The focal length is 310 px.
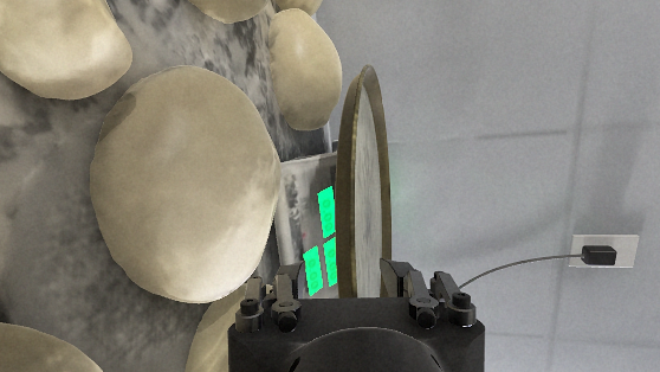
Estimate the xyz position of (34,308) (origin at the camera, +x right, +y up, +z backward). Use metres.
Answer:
(-0.142, -0.059, -0.155)

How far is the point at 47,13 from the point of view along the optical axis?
0.138 m

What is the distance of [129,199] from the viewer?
17.7 cm

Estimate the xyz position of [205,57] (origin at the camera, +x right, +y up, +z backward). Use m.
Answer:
(-0.113, 0.117, -0.287)

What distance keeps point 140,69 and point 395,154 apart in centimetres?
54.6

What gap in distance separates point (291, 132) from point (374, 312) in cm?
39.0

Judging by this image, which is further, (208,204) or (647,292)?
(647,292)

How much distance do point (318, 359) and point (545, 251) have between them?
0.776 m

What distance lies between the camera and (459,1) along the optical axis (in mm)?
570

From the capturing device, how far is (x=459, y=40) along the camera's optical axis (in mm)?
590

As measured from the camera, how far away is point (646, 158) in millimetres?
579

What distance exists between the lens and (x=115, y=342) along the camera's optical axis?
0.194m

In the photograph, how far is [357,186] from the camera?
14.72 inches

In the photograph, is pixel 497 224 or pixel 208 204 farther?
pixel 497 224

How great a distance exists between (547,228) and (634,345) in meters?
0.360

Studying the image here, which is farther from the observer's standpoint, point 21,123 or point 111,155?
point 111,155

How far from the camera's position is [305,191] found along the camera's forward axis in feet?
1.287
